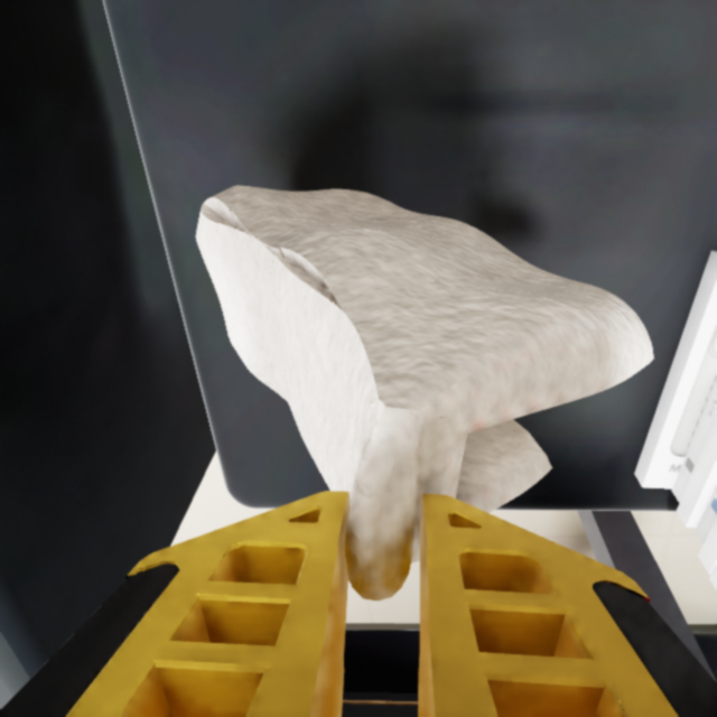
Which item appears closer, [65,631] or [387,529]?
[387,529]

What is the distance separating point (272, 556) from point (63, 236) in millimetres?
239

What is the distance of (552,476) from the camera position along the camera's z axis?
0.40m

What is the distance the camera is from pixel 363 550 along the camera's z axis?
0.255 ft

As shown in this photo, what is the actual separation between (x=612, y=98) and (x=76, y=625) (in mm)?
382

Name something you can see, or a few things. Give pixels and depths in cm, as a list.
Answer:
- white box (699, 436): 35.1 cm

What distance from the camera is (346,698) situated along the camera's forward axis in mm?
1337

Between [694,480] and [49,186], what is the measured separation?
41.4 cm

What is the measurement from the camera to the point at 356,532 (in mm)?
78

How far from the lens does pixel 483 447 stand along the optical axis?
127 millimetres

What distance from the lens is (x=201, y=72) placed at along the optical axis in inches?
11.25

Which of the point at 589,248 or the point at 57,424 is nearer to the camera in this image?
the point at 57,424

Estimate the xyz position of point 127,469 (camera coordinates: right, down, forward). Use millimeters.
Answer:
(-135, 65, 308)

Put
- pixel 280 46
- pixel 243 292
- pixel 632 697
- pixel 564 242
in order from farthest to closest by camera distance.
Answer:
pixel 564 242, pixel 280 46, pixel 243 292, pixel 632 697

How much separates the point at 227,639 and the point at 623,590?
0.05 metres

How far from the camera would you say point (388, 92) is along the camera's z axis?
11.18 inches

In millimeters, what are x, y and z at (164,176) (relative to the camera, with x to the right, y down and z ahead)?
(-116, -109, 316)

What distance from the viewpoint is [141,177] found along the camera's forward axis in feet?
1.09
